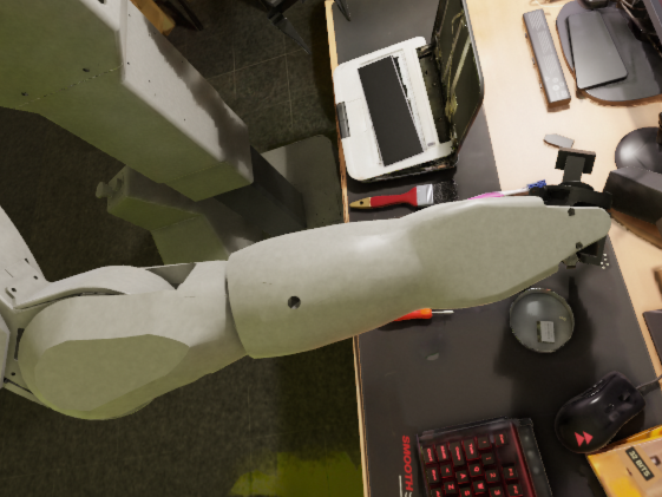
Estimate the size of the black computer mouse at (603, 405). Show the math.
Real size ≈ 12.1 cm
Opposite edges: (563, 445), (629, 381)
Size in pixels = √((629 - 563)² + (445 - 381)²) = 92 px
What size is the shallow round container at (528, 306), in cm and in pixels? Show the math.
Real size ≈ 9.1 cm
Opposite edges: (519, 342), (562, 298)
Size in pixels = √((562 - 519)² + (342 - 298)²) = 62 px
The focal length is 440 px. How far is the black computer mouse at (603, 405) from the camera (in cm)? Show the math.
Depth = focal length × real size / size in pixels = 440 × 12.1 / 92 = 57.9 cm
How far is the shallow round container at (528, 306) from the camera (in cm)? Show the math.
Depth = focal length × real size / size in pixels = 440 × 9.1 / 62 = 64.6 cm
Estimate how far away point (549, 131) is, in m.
0.754
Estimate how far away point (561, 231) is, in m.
0.379
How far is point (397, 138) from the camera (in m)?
0.785
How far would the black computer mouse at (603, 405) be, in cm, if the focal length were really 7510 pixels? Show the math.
Depth = focal length × real size / size in pixels = 7510 × 12.1 / 92 = 987.7 cm
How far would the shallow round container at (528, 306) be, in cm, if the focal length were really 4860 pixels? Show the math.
Depth = focal length × real size / size in pixels = 4860 × 9.1 / 62 = 713.3 cm
